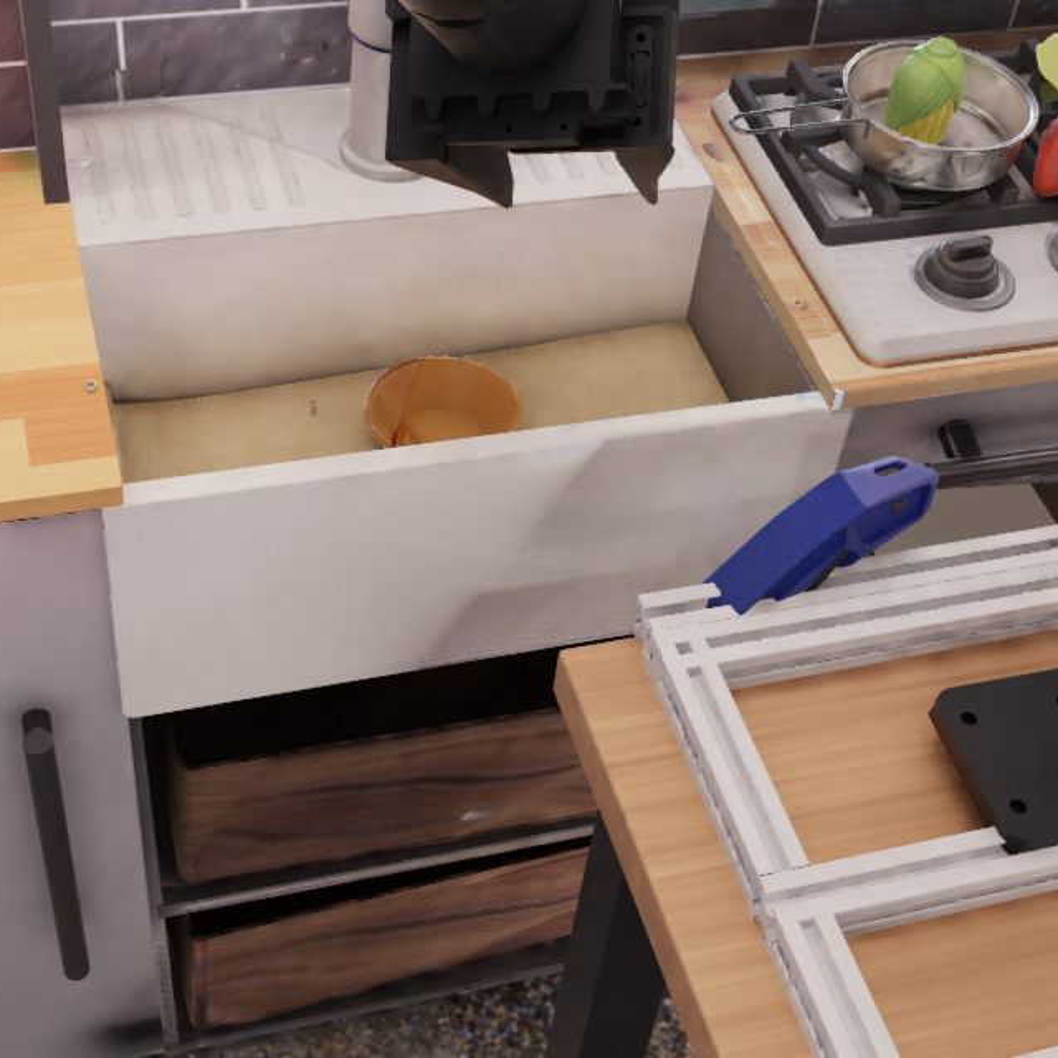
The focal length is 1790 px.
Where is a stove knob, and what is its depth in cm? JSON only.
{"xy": [949, 268], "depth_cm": 84.9}
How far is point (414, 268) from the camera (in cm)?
90.9
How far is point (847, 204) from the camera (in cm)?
89.9
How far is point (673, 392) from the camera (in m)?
0.945
